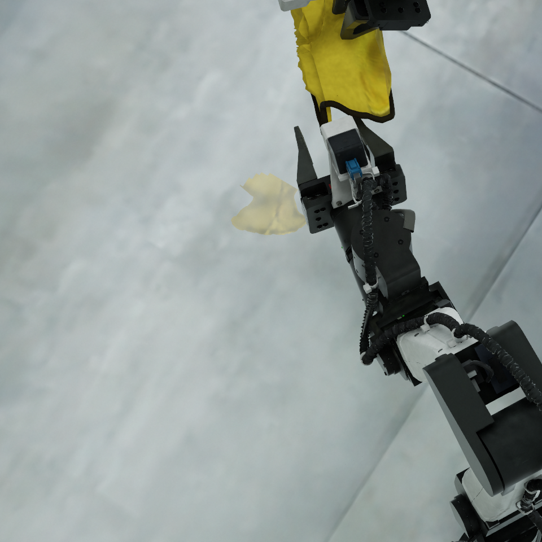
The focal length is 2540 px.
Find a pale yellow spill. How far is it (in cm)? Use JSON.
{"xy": [269, 208], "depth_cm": 269.6}
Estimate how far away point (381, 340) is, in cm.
238.4
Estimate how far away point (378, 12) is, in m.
2.371
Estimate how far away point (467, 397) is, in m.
2.185
